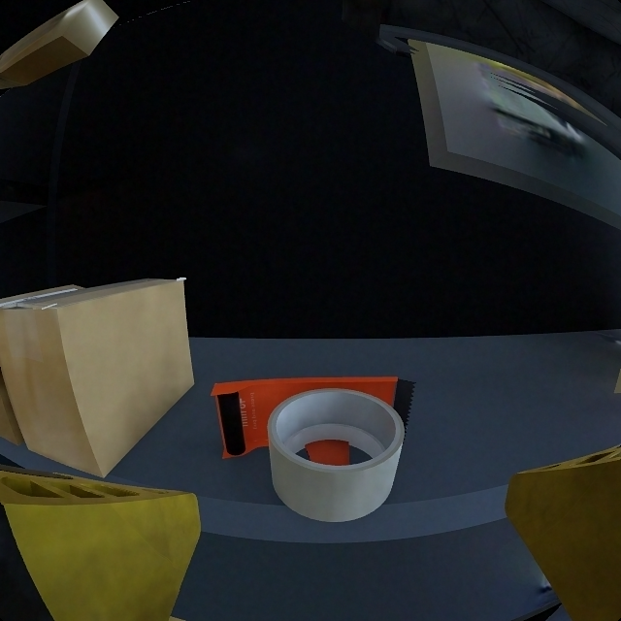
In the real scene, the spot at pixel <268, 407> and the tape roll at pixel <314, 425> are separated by 1.5 in, point to point.
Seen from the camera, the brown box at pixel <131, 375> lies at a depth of 8.7 in.
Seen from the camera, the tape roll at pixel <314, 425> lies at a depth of 8.6 in.
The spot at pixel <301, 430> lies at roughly 8.4 in from the camera.
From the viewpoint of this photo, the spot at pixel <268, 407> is 8.9 in away.
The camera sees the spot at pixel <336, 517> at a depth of 5.8 in.
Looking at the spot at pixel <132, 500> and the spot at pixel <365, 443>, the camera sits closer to the spot at pixel <132, 500>.
